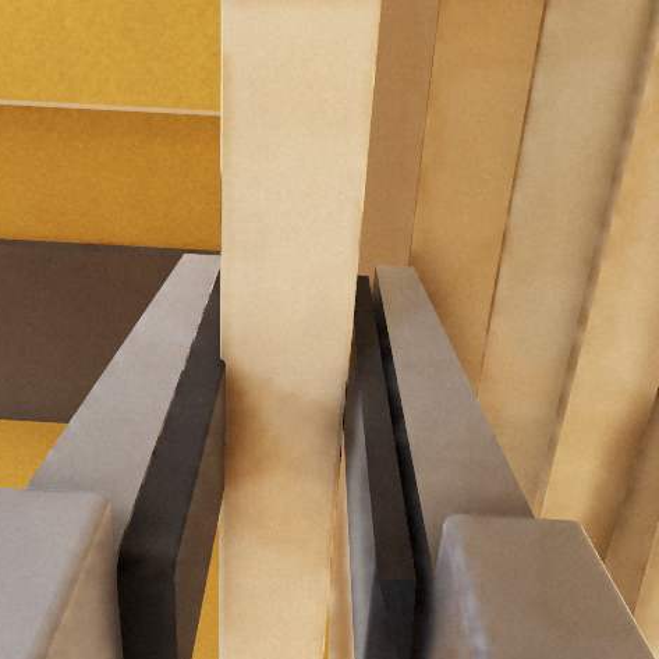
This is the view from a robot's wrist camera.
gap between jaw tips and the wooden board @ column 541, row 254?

0.029 m

